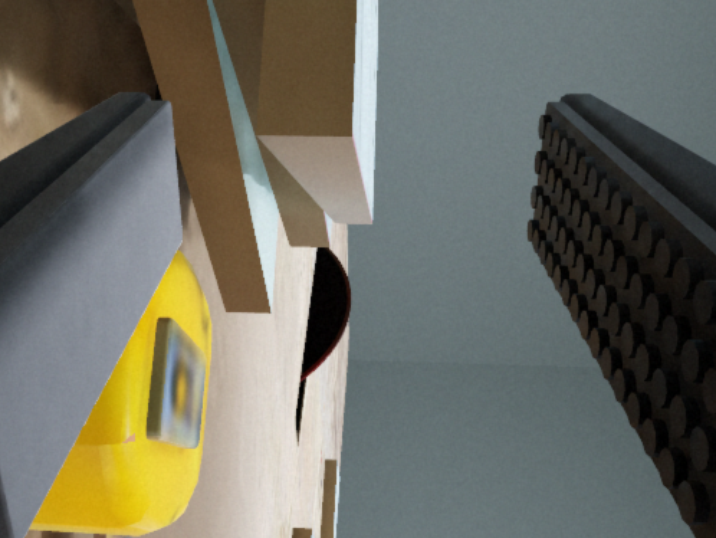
lens-to-spot at (555, 235) distance: 10 centimetres.
the spot at (161, 243) depth: 10 centimetres.
closer one (the spot at (168, 55), the spot at (109, 183)): The spot at (109, 183).
the spot at (271, 238) vs the spot at (85, 258) nearer: The spot at (85, 258).
